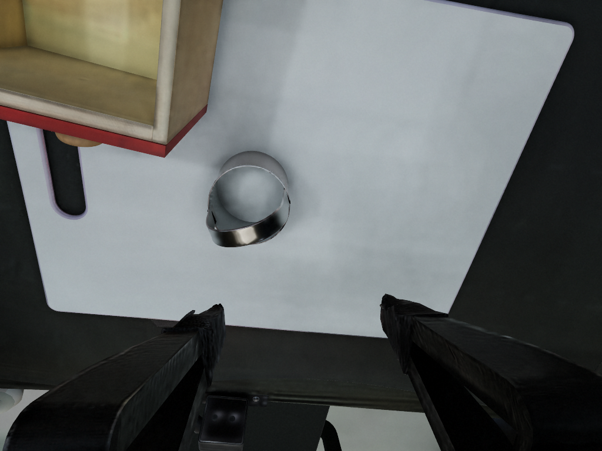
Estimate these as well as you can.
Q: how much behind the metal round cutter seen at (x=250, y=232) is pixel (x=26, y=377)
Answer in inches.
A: 6.0 in
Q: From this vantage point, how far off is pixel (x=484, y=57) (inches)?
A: 8.9 in
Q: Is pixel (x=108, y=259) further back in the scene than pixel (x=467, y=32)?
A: Yes
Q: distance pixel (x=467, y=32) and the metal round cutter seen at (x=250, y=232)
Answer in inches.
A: 7.3 in
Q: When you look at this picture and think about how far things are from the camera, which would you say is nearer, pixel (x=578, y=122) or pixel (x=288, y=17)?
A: Pixel (x=288, y=17)
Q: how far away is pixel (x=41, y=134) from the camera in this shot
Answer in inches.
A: 9.3 in
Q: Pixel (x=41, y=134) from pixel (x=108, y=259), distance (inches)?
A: 4.1 in
